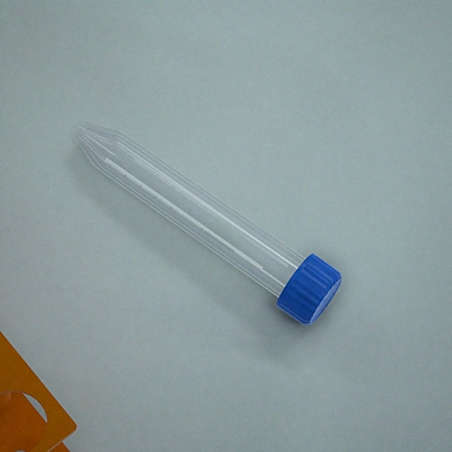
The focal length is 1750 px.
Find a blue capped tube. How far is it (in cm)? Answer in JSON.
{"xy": [143, 182], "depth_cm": 58.5}
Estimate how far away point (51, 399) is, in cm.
47.5
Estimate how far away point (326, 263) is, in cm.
57.9
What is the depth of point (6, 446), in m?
0.516
